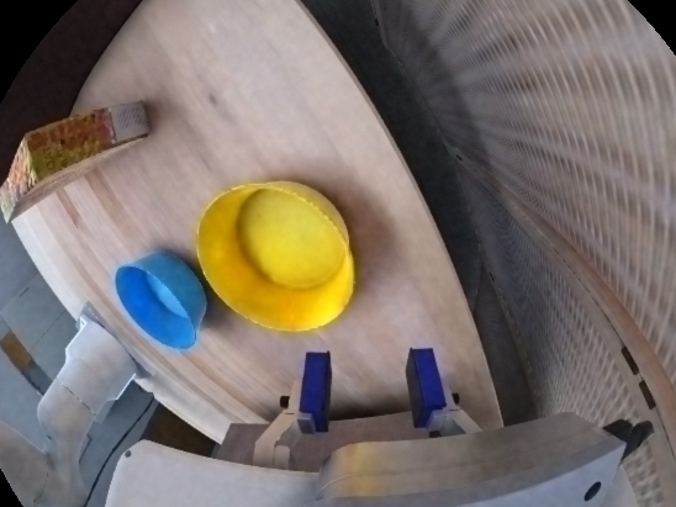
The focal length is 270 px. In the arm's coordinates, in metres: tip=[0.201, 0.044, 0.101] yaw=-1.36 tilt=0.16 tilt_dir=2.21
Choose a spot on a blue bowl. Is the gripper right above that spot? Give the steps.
Blue bowl: pixel (167, 280)
Spot straight below the gripper: (381, 261)
Offset right in the image ≈ -0.189 m
Offset up in the image ≈ -0.010 m
Image right, in the arm's axes = (cos(yaw), sin(yaw)) = (cos(-1.36), sin(-1.36)) = (0.209, -0.978)
Image up, in the arm's axes = (-sin(yaw), cos(yaw)) = (0.978, 0.209)
Move = offset right × image right + offset up × image up = -0.189 × (0.209, -0.978) + (-0.010) × (0.978, 0.209) = (-0.049, 0.183) m
Goal = tip + move = (0.201, 0.044) + (-0.049, 0.183) = (0.152, 0.227) m
Distance to move = √((-0.049)² + 0.183²) = 0.189 m
Lined up (within 0.02 m)? 0.189 ≥ 0.02, so no
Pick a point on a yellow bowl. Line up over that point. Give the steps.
Yellow bowl: pixel (267, 259)
Spot straight below the gripper: (381, 261)
Offset right in the image ≈ -0.096 m
Offset up in the image ≈ -0.004 m
Image right, in the arm's axes = (cos(yaw), sin(yaw)) = (cos(-1.36), sin(-1.36)) = (0.209, -0.978)
Image up, in the arm's axes = (-sin(yaw), cos(yaw)) = (0.978, 0.209)
Move = offset right × image right + offset up × image up = -0.096 × (0.209, -0.978) + (-0.004) × (0.978, 0.209) = (-0.024, 0.093) m
Goal = tip + move = (0.201, 0.044) + (-0.024, 0.093) = (0.177, 0.137) m
Distance to move = √((-0.024)² + 0.093²) = 0.096 m
Lined up to begin with (within 0.02 m)? 0.096 ≥ 0.02, so no
